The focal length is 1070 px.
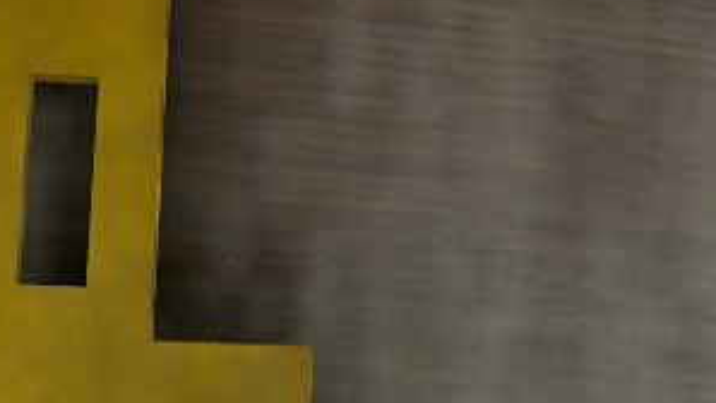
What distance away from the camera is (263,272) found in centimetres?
16.9

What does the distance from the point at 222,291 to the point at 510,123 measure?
5.5 centimetres

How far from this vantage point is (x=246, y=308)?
0.550 ft

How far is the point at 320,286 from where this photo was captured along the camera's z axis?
0.557ft

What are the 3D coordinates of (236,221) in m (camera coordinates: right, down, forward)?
(-0.019, 0.003, 0.170)

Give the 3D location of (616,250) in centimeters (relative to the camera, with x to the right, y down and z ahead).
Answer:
(4.2, 0.8, 17.8)

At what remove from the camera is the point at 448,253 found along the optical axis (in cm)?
17.4

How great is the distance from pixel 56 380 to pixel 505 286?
7.3cm

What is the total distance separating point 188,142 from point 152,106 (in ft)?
0.07

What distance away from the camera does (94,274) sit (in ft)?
0.47

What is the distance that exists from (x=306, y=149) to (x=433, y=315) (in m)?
0.03

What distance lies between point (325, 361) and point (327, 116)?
0.130 ft

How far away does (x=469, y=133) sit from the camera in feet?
0.58

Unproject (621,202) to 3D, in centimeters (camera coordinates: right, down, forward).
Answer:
(4.3, 0.0, 17.9)

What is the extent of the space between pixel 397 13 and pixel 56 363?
8.1 centimetres

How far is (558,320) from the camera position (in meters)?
0.17

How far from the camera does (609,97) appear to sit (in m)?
0.18

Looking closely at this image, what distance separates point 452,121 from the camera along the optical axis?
0.582ft
